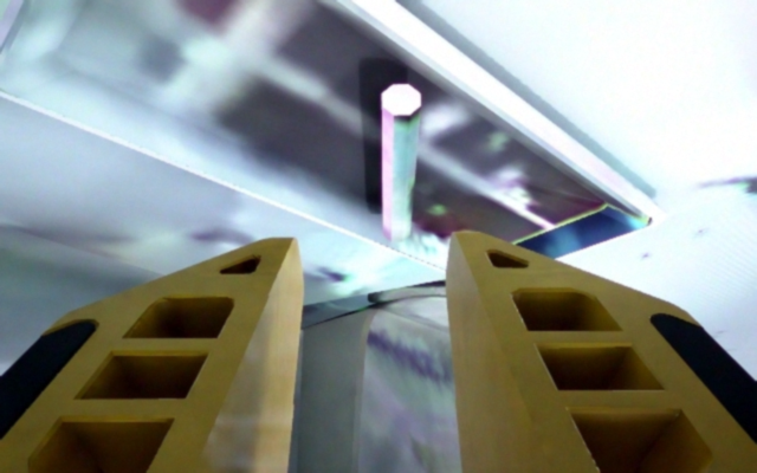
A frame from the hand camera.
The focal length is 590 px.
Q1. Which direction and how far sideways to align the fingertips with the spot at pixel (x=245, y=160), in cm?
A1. 3.1 left

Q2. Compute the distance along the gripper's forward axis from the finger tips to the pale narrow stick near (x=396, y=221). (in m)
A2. 0.038

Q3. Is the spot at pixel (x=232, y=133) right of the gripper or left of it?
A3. left

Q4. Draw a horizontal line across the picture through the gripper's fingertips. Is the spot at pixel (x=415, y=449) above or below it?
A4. below

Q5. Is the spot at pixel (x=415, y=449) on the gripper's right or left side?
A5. right

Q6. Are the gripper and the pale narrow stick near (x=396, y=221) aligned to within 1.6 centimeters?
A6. no

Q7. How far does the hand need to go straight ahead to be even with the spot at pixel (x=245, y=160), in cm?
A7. 3.9

